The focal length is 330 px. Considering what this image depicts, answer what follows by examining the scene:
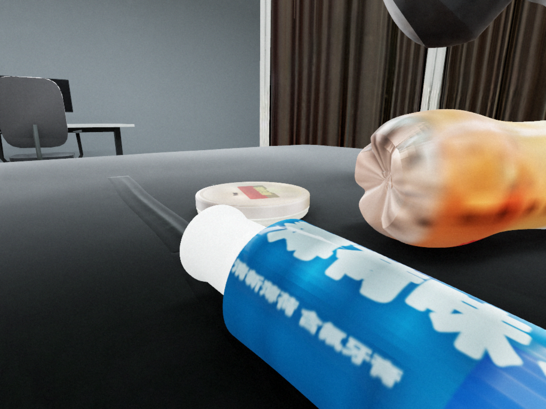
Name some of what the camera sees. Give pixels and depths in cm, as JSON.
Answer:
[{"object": "drink bottle", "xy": [414, 186], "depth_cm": 13.3}]

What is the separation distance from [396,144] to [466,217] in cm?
4.1

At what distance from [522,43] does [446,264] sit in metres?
0.886

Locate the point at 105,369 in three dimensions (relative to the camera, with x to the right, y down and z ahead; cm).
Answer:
(-4.3, 4.3, 8.5)

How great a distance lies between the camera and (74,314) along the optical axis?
0.109m

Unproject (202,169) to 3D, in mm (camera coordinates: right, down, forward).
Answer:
(-92, -46, 427)

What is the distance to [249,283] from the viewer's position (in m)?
0.073

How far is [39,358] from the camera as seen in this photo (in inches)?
3.48

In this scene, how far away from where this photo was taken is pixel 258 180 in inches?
13.62

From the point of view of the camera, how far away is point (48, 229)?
0.192 metres

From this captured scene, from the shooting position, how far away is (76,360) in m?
0.088

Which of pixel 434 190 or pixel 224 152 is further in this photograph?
pixel 224 152

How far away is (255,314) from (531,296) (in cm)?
11.1

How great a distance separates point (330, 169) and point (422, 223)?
0.972ft

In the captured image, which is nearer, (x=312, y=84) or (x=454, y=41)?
(x=454, y=41)

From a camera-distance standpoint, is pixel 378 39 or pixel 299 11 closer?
pixel 299 11

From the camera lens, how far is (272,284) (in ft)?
0.228

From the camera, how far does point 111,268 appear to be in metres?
0.142
